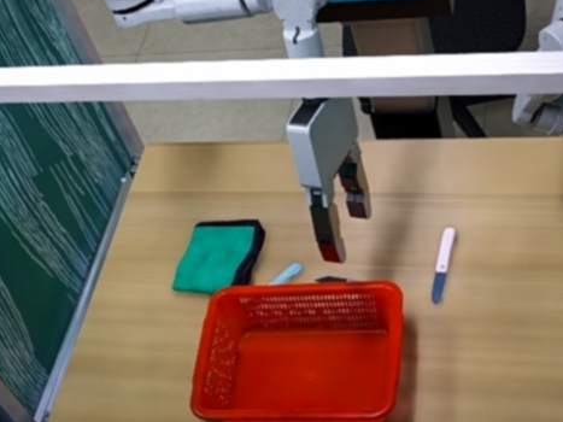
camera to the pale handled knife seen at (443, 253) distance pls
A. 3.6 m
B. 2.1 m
B.
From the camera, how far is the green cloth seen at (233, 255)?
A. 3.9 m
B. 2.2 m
B.
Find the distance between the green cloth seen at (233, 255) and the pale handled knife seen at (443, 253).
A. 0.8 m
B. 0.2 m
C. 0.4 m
C.
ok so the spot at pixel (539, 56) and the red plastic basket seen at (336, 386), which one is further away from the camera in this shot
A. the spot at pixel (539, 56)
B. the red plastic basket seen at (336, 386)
B.
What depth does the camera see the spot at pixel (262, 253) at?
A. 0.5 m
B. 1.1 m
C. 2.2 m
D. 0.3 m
C.
